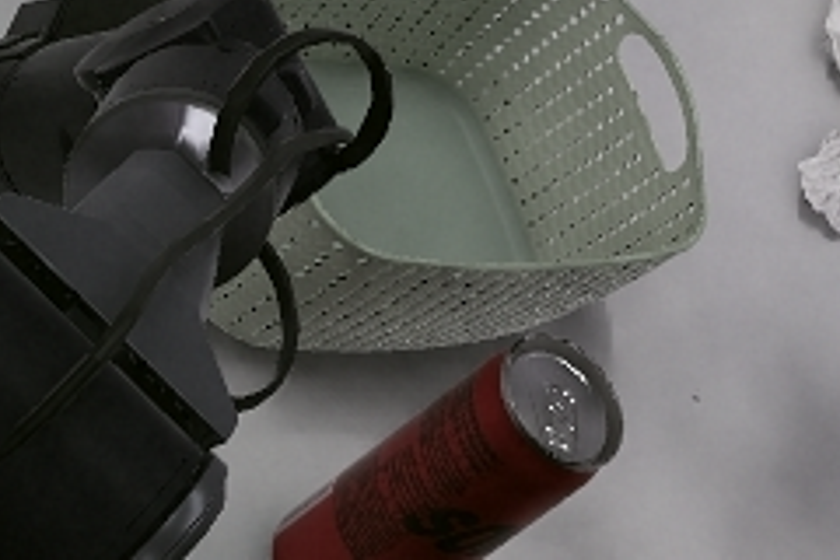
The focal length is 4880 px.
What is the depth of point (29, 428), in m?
1.124
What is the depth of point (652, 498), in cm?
195.9
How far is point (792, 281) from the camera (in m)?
2.093
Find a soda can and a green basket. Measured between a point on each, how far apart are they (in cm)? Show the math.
Soda can: at (498, 428), depth ≈ 171.1 cm
Green basket: at (442, 267), depth ≈ 180.1 cm
Offset across the image ≈ 5.8 cm
Depth offset = 180.1 − 171.1 = 9.0 cm
Distance = √(offset across the image² + depth offset²) = √(5.8² + 9.0²) = 10.7 cm
